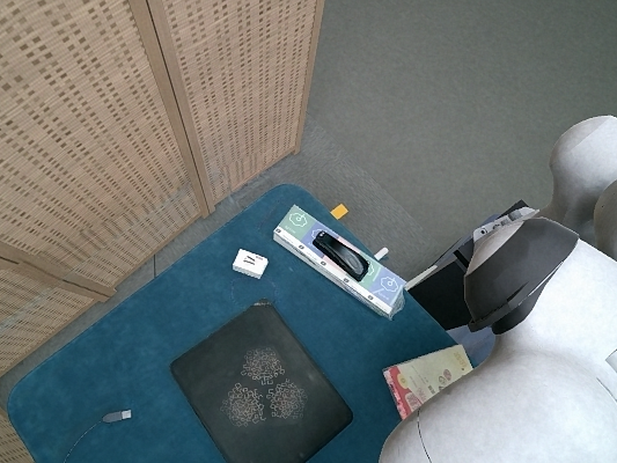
The estimated depth of the black stapler at pixel <331, 248> from the camera is seventy-seven centimetres.
As far as I can tell, the surface at <309, 38> is one hundred twenty centimetres from the camera.
From where the picture was taken, the surface at <391, 314> is about seventy-nine centimetres away.
The estimated depth of the surface at <543, 326> from the camera is thirty-one centimetres.
Looking at the surface at <227, 344> and the surface at <163, 114>, what sits nearer the lens is the surface at <227, 344>.
Between the long colourful box at pixel <294, 232> and the surface at <298, 45>, the nearer to the camera turns out to be the long colourful box at pixel <294, 232>.
